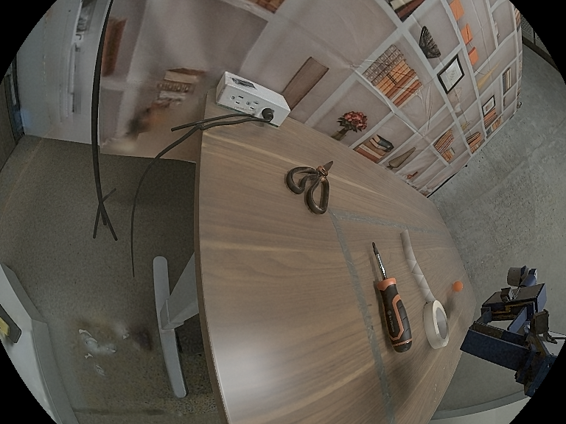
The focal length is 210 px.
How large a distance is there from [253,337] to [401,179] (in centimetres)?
92.4

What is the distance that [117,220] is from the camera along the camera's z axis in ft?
2.842

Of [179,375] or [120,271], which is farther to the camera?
[120,271]

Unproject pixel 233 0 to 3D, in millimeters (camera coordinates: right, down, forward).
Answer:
(-78, -332, 211)

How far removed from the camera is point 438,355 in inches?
12.62

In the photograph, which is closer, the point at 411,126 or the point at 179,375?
the point at 411,126

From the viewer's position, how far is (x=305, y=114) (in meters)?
0.480

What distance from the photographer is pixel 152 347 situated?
2.207 feet

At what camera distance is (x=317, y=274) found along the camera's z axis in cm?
25.6

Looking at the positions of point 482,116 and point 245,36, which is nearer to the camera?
point 245,36

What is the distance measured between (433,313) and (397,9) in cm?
62.7

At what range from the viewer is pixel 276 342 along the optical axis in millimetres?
178

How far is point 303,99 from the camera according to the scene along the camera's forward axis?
433 millimetres

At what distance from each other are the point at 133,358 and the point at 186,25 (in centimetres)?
109.2

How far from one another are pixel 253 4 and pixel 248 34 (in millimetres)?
61

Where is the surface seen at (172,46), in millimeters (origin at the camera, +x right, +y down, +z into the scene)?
(-182, -272, 243)

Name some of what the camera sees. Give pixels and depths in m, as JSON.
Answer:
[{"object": "white power strip", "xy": [259, 100], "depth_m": 0.349}, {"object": "scissors", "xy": [318, 171], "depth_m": 0.377}, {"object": "white masking tape", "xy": [432, 325], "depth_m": 0.325}]

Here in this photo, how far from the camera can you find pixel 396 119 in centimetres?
52.5
